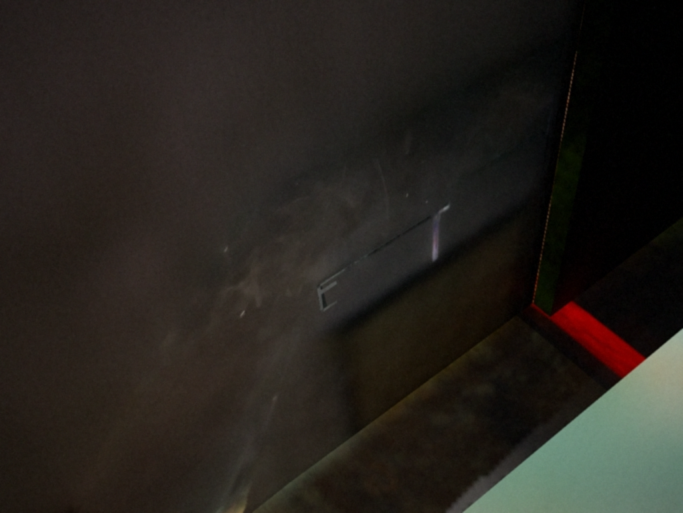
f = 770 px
Estimate the distance from the camera to the spot at pixel 619,61. Reply in plain English. -> 2.43m.
Say the depth of the spot at pixel 661,227. Reply in plain English. -> It's about 3.58m away.
i need the depth for the spot at pixel 593,51
Reply in plain English. -> I'd say 2.38m.
Tell me the distance between the spot at pixel 661,227 and the spot at pixel 619,61. Reply in plain English. -> approx 1.38m
For the log: distance between the spot at pixel 531,292 and the spot at pixel 606,72? Reply in plain English. -> Approximately 1.18m.
Ranking the spot at pixel 606,72 and the spot at pixel 531,292 by distance from the camera, which comes out farther? Reply in plain English. -> I think the spot at pixel 531,292.
